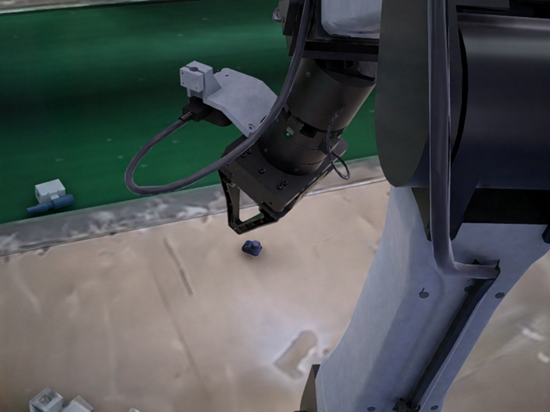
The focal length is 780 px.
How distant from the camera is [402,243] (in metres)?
0.323

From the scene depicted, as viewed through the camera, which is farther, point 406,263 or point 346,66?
point 346,66

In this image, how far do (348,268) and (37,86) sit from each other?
437 millimetres

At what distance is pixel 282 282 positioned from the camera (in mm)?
725

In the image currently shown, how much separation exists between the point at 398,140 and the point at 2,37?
2.722 feet

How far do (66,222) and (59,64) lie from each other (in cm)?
29.4

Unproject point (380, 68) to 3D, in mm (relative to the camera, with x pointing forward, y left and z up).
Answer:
(303, -41, 53)

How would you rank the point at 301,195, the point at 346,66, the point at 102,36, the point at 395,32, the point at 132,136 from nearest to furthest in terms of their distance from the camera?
the point at 395,32 < the point at 346,66 < the point at 301,195 < the point at 132,136 < the point at 102,36

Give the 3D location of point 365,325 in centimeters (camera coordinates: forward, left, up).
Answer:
(38.3, -4.4, -5.9)

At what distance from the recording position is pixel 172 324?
0.672 m

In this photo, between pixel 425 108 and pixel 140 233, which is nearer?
pixel 425 108

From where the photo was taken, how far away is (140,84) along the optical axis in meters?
0.950

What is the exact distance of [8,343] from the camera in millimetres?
635

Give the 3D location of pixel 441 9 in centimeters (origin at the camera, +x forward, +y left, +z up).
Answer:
(20.5, -4.4, 5.1)

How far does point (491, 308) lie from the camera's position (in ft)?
1.113

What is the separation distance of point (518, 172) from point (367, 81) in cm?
29.4

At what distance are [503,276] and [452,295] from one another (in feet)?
0.072

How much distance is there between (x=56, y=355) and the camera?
0.632 meters

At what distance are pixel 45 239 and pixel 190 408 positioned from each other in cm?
22.4

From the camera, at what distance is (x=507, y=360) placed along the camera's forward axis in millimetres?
690

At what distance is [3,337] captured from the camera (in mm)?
639

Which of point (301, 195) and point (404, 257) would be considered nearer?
point (404, 257)

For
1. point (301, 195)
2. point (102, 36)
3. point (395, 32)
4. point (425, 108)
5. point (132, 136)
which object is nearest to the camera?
point (425, 108)
